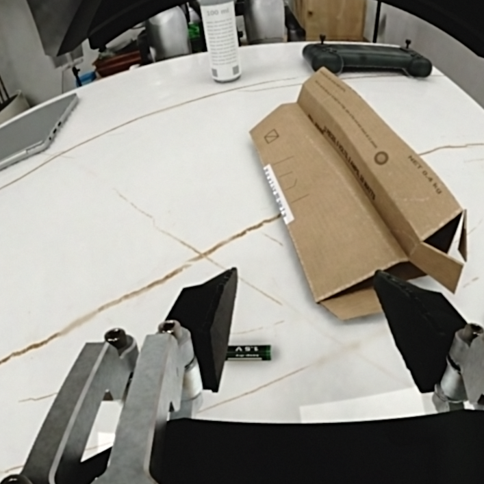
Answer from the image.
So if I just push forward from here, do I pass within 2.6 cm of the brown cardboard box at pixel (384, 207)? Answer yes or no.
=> No
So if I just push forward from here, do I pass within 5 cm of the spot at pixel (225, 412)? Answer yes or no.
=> No
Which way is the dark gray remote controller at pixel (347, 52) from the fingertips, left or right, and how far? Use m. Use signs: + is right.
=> 0.087
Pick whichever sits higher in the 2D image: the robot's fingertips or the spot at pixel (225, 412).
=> The robot's fingertips
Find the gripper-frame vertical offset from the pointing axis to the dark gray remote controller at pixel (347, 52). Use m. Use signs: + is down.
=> -0.220
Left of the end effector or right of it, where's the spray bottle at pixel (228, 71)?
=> left
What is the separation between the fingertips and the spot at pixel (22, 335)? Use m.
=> 0.249
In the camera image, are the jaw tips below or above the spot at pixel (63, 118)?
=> Below
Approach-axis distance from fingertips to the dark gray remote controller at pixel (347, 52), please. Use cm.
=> 35.8
